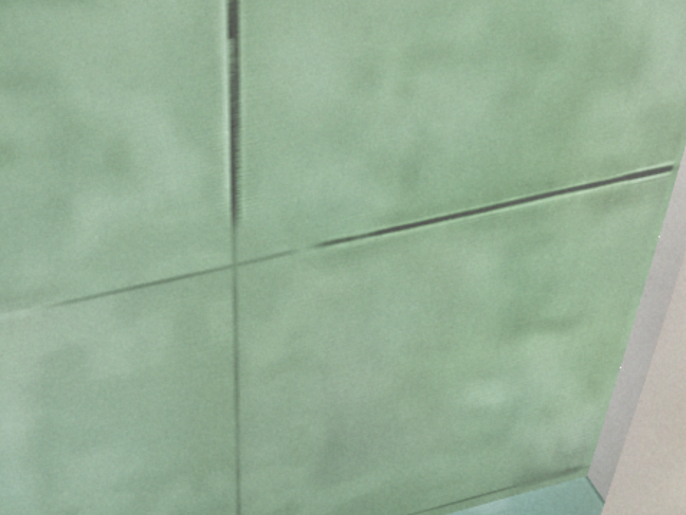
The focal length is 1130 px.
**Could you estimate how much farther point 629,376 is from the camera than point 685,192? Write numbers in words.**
eight centimetres

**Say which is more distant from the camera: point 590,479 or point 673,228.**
point 590,479

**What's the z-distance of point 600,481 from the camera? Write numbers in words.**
sixty-two centimetres

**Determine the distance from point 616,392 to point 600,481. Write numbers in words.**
six centimetres

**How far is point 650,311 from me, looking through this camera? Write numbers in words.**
fifty-four centimetres

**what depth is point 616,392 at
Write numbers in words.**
fifty-nine centimetres

